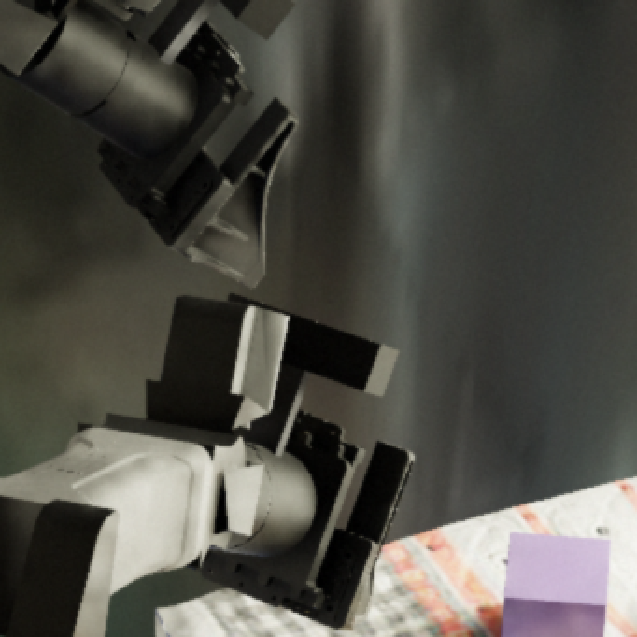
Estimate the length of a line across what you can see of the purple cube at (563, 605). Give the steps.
True size ≈ 6.0 cm
Opposite edges: (502, 601), (606, 609)
Size in the image = sqrt((606 - 502)^2 + (609 - 601)^2) = 104 px
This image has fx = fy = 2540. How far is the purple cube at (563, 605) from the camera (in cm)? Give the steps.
Distance = focal length * true size / size in the image = 2540 * 6.0 / 104 = 146.5 cm
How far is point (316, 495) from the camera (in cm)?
132.6
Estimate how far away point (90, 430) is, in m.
1.16
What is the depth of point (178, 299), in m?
1.24
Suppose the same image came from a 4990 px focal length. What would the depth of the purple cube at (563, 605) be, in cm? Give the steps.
Distance = focal length * true size / size in the image = 4990 * 6.0 / 104 = 287.9 cm
